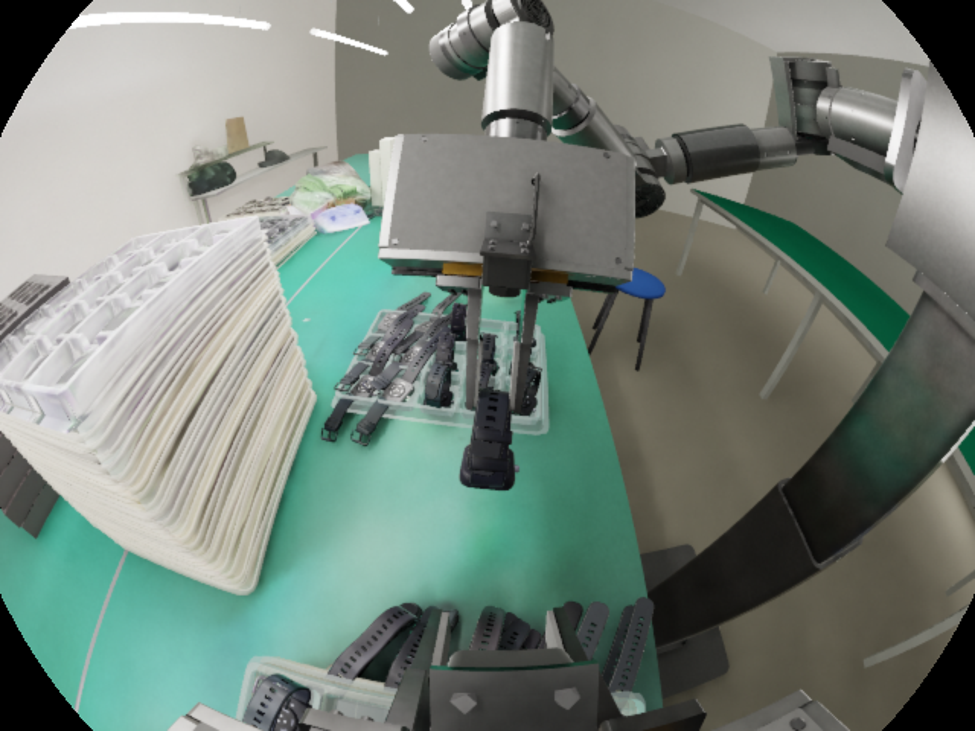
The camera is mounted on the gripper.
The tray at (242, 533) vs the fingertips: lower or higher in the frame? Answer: higher
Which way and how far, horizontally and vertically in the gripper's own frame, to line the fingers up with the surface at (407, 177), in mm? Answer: left: 52, then up: 223
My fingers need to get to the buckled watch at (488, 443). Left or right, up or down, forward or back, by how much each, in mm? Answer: left: 4, then up: 65, then forward: 84
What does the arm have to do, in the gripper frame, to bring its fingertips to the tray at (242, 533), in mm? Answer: left: 246, then down: 52, then forward: 160
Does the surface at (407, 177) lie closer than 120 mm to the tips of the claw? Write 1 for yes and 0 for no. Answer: 0
